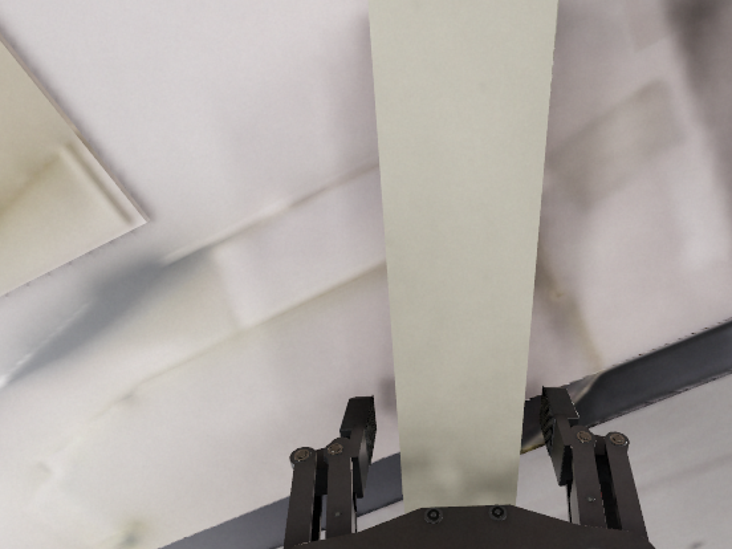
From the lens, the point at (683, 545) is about 19.7 cm away.
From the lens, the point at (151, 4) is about 13.9 cm away.
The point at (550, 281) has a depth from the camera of 15.4 cm.
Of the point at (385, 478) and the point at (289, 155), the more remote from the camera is the point at (385, 478).
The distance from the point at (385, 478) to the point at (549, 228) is 12.9 cm.
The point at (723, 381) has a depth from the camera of 15.6 cm.
